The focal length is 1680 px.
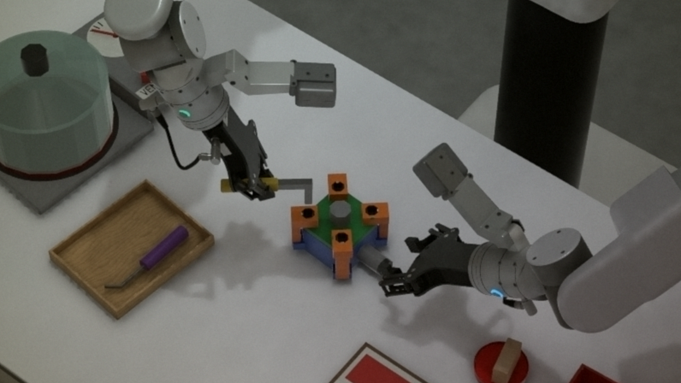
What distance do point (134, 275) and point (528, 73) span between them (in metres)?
0.589

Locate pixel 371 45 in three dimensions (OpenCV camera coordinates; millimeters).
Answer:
(59, -275, 3168)

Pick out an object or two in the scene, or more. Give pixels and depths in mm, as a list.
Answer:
- hex key (304, 184): 1877 mm
- housing (346, 256): 1902 mm
- light brown wooden stamp (501, 365): 1827 mm
- transparent dome cover (65, 126): 1957 mm
- pick (164, 245): 1947 mm

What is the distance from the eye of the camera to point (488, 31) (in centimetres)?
319.3

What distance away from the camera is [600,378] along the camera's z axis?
1.818m

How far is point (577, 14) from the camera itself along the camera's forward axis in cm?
201.6

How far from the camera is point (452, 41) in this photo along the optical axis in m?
3.176

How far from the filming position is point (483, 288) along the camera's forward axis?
1.761 m

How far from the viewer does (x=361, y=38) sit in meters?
3.178

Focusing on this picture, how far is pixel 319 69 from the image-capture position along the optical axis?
173.7 centimetres

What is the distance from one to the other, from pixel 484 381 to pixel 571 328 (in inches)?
7.34

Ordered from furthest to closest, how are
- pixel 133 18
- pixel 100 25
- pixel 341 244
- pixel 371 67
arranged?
pixel 371 67
pixel 100 25
pixel 341 244
pixel 133 18

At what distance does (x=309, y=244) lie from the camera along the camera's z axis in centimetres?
195.4

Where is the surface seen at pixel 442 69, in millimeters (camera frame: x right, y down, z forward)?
(191, -227, 3133)

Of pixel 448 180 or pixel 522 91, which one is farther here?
pixel 522 91

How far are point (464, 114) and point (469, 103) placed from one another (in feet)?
1.155

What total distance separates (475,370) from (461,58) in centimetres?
137.2

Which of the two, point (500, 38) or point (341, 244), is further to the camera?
point (500, 38)
